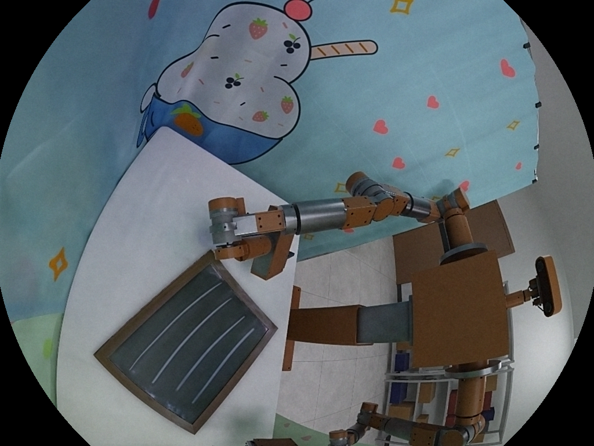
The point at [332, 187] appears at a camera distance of 740 mm.
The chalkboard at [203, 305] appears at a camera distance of 444 mm.
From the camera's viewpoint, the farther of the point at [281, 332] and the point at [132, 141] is the point at [281, 332].
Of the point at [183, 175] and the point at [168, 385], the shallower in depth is the point at [168, 385].
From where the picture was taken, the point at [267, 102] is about 514 mm away.
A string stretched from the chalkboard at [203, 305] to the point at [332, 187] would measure 563 mm.
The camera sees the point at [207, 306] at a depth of 449 mm.
